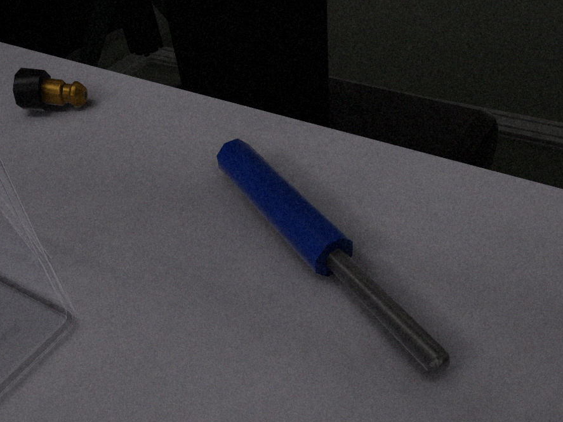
Prompt: I want to know how far the point at (355,264) is from the camera. [centimeters]
Response: 15.1

Prompt: I want to know how far the punch located at (337,250) is from the camera. [centimeters]
Response: 15.6

Prompt: I want to know how far the point at (363,86) is from the camera. [centimeters]
Response: 90.6

Prompt: I want to know how far the point at (315,231) is from the camera. [centimeters]
Response: 15.7

Prompt: I want to know how far the nozzle located at (30,89) is from the camera. [centimeters]
Response: 25.1

Prompt: I want to know how far the point at (233,153) is from the camera. [centimeters]
Response: 19.5

Prompt: 160 centimeters: is the point at (354,92) farther than that from the camera? Reply YES or NO.
Response: NO

